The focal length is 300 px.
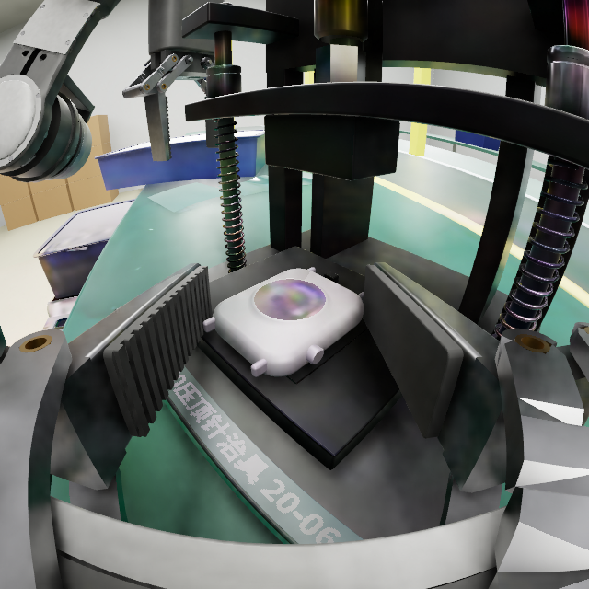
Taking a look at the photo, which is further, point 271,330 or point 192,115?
point 192,115

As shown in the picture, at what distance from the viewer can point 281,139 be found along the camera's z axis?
3.54 inches

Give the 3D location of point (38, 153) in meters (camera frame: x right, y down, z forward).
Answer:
(-0.194, -0.107, 0.153)

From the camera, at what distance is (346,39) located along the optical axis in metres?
0.07

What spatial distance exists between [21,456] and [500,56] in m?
0.14

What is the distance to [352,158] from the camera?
7.5 cm

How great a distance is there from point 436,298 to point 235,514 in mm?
90

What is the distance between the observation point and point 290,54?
123mm

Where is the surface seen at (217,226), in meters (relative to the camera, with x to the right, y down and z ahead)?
(-0.076, -0.067, 0.287)

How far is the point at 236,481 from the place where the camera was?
2.91 inches

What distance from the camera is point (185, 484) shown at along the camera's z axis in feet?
0.29

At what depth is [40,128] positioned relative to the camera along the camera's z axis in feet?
0.43

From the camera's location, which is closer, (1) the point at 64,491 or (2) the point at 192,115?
(1) the point at 64,491

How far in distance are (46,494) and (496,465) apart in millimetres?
58

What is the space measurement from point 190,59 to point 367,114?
0.859 feet

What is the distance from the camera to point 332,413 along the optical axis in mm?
83

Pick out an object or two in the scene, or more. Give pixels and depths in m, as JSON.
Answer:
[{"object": "dark bin", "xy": [67, 268], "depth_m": 0.728}]

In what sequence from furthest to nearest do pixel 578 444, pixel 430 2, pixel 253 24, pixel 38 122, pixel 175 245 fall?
pixel 175 245, pixel 38 122, pixel 253 24, pixel 430 2, pixel 578 444
